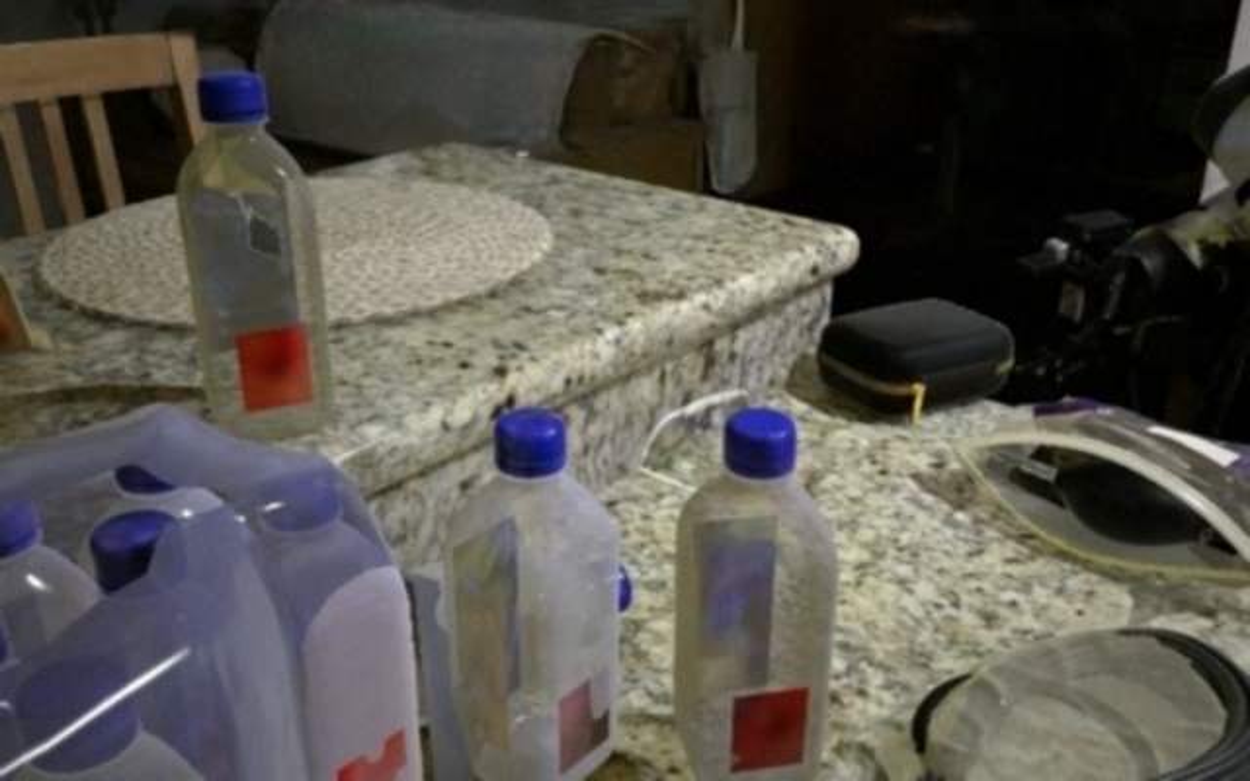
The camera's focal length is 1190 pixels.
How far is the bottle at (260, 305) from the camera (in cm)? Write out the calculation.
Actual size ~ 15.9 cm
Edges: (233, 123), (281, 437)
Size in the image = sqrt((281 - 233)**2 + (437 - 123)**2) = 318 px
Depth = focal length * actual size / size in the image = 1190 * 15.9 / 318 = 59.5 cm
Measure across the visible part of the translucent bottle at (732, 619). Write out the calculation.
Actual size ~ 7.5 cm
Edges: (675, 619), (835, 619)
Size in the image = 835 - 675 = 160 px
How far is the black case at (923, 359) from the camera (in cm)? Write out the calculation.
Actual size ~ 15.0 cm
Edges: (822, 380), (1013, 342)
Size in the image = sqrt((1013 - 822)**2 + (380 - 342)**2) = 195 px
Depth = focal length * actual size / size in the image = 1190 * 15.0 / 195 = 91.5 cm
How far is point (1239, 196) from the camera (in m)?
1.022
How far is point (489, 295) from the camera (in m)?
0.820
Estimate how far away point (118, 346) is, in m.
0.732
